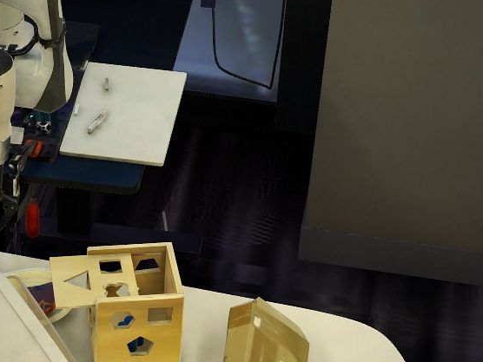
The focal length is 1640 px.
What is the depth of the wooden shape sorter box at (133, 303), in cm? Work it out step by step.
Actual size ≈ 20.2 cm
Edge pixels: (55, 308), (184, 301)
Size in pixels = √((184 - 55)² + (308 - 301)²) = 129 px
Depth = focal length · actual size / size in pixels = 1640 · 20.2 / 129 = 256.8 cm
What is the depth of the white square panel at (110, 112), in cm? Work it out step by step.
Actual size ≈ 18.6 cm
Edge pixels: (73, 108), (175, 119)
Size in pixels = √((175 - 73)² + (119 - 108)²) = 103 px
Depth = focal length · actual size / size in pixels = 1640 · 18.6 / 103 = 296.2 cm
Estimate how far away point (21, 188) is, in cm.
283.1
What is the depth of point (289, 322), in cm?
264.9
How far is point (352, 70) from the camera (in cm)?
374.6
